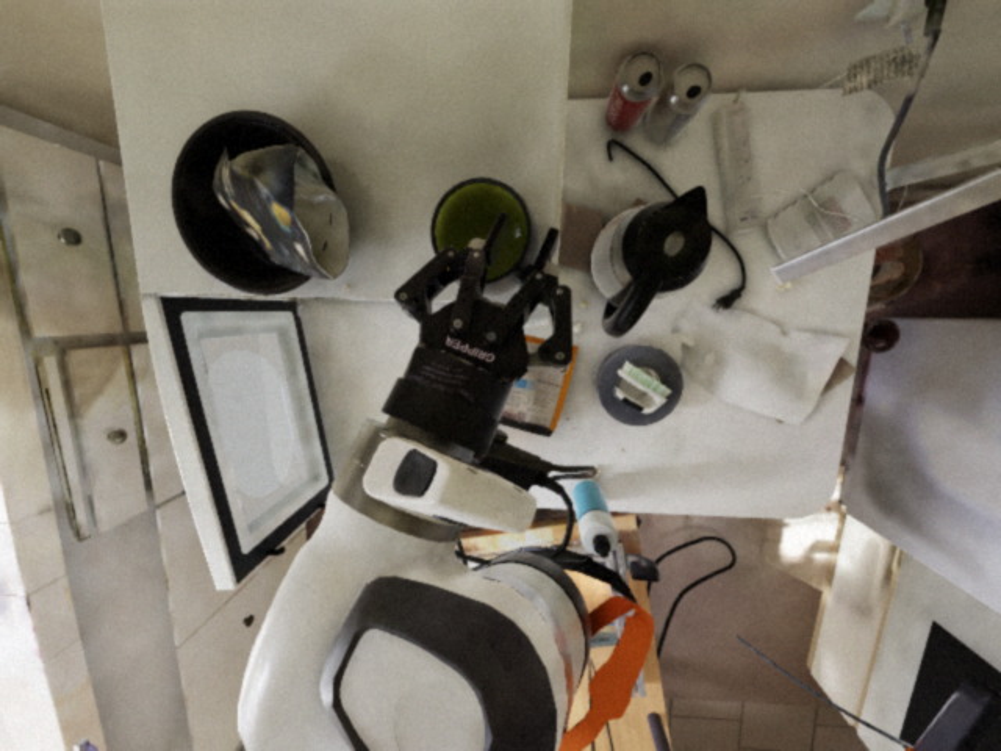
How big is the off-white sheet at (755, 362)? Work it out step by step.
Actual size ≈ 25.3 cm
Edge pixels: (693, 344), (825, 382)
Size in the image = √((825 − 693)² + (382 − 344)²) = 137 px
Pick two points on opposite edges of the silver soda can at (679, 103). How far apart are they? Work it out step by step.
Actual size ≈ 6.4 cm
Edge pixels: (661, 92), (697, 114)
Size in the image = √((697 − 661)² + (114 − 92)²) = 42 px
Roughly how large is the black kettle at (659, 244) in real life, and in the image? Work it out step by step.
Actual size ≈ 19.0 cm
Edge pixels: (600, 291), (706, 208)
Size in the image = √((706 − 600)² + (291 − 208)²) = 135 px
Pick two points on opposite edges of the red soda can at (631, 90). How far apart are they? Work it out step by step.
Actual size ≈ 6.3 cm
Edge pixels: (614, 82), (651, 100)
Size in the image = √((651 − 614)² + (100 − 82)²) = 41 px
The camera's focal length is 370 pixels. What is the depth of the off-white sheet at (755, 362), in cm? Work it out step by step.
Distance = focal length × actual size ÷ size in the image = 370 × 25.3 ÷ 137 = 68.3 cm
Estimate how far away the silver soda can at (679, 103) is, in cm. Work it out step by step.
Distance = focal length × actual size ÷ size in the image = 370 × 6.4 ÷ 42 = 56.4 cm
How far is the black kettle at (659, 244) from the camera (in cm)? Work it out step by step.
Distance = focal length × actual size ÷ size in the image = 370 × 19.0 ÷ 135 = 52.1 cm
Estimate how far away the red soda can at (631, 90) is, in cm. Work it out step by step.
Distance = focal length × actual size ÷ size in the image = 370 × 6.3 ÷ 41 = 56.9 cm
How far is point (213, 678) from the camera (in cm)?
118.7
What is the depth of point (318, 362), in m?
0.80
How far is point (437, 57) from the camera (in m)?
0.40
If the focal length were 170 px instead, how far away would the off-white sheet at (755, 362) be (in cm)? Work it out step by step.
Distance = focal length × actual size ÷ size in the image = 170 × 25.3 ÷ 137 = 31.4 cm
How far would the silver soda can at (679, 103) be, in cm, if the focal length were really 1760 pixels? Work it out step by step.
Distance = focal length × actual size ÷ size in the image = 1760 × 6.4 ÷ 42 = 268.2 cm
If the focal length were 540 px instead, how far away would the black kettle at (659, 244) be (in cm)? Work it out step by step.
Distance = focal length × actual size ÷ size in the image = 540 × 19.0 ÷ 135 = 76.0 cm
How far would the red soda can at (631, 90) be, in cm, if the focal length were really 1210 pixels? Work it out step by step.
Distance = focal length × actual size ÷ size in the image = 1210 × 6.3 ÷ 41 = 185.9 cm
